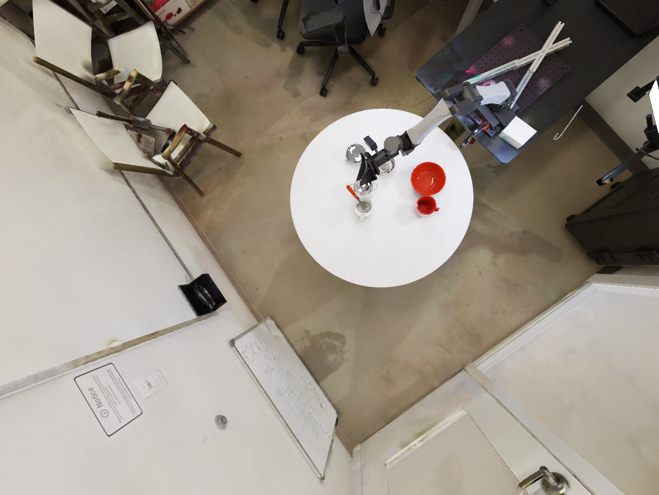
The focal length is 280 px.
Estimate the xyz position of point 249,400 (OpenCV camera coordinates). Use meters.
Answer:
(-0.403, 0.768, 1.387)

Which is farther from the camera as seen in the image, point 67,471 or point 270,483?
point 270,483

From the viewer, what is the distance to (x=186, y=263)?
172.5 centimetres

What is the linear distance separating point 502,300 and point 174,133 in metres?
2.609

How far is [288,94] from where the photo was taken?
2.242m

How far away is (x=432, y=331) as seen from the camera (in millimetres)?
2034

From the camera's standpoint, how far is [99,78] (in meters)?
1.739

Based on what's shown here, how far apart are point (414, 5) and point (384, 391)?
2996mm

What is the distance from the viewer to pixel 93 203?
1322 millimetres

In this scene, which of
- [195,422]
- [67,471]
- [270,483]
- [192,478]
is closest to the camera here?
[67,471]

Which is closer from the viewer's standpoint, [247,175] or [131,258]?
[131,258]

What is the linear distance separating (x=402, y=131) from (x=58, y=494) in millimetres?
1692

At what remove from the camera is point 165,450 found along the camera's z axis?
87.5cm

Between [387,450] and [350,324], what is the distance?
81.9cm

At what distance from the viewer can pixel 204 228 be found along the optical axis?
2239 mm

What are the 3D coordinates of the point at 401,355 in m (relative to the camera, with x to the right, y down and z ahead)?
(0.536, 0.796, 2.043)

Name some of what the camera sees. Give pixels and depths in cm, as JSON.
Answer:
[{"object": "whiteboard", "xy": [310, 427], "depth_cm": 166.2}, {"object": "office chair", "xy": [337, 25], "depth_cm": 157.0}, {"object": "white box", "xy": [515, 136], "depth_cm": 119.7}, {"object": "armchair", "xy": [116, 140], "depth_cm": 168.4}]

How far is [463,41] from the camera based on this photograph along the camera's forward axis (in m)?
1.288
